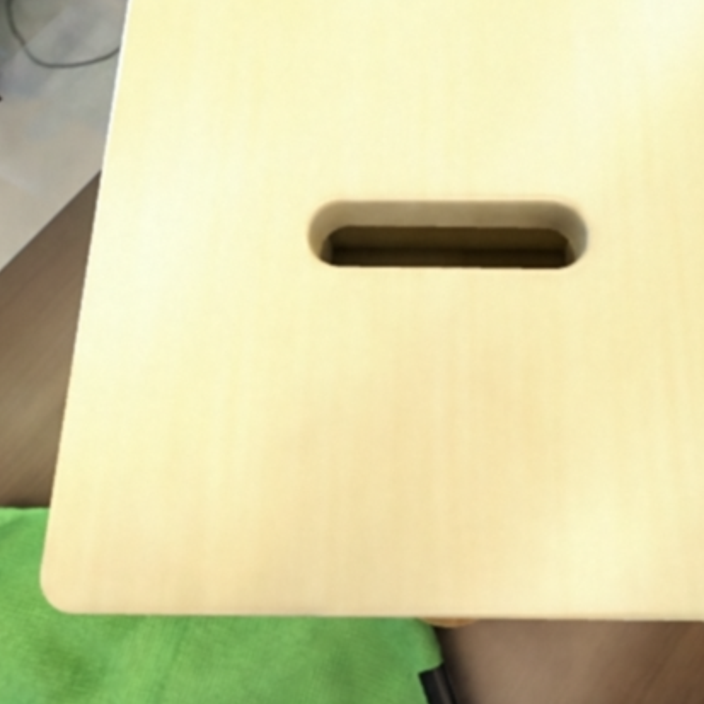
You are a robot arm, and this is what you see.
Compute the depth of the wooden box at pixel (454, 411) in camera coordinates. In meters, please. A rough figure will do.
0.08
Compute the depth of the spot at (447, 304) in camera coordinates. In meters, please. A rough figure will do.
0.09
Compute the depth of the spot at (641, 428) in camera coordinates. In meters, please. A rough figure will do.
0.07
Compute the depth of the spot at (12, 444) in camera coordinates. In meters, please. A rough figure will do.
0.22
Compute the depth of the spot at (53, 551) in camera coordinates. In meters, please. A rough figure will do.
0.09
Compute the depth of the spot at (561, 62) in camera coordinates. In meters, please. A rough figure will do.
0.10
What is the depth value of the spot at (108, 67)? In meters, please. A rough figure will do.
1.33
